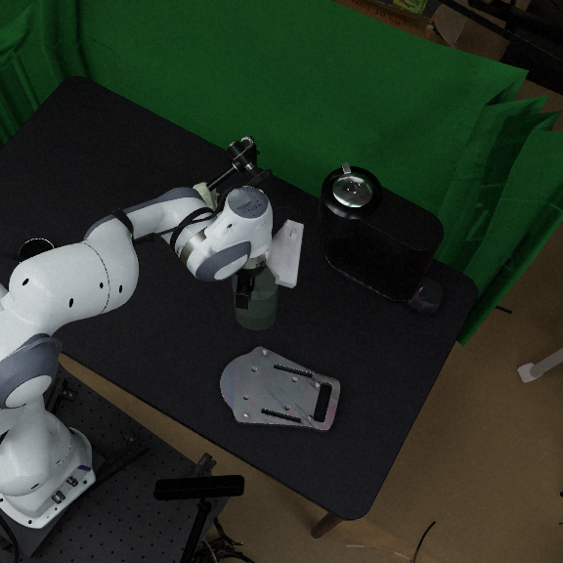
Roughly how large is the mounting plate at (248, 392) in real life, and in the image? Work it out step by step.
Physical span ≈ 28.4 cm
Edges: (220, 382), (339, 393)
Span in pixels = √((339 - 220)² + (393 - 382)²) = 120 px
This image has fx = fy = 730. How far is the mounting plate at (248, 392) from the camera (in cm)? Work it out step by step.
Depth = focal length × physical span / span in pixels = 730 × 28.4 / 120 = 172.8 cm
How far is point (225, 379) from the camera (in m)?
1.716
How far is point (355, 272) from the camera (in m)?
1.821
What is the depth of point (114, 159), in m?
1.971
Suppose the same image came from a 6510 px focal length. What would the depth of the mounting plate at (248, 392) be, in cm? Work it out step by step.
Depth = focal length × physical span / span in pixels = 6510 × 28.4 / 120 = 1540.7 cm
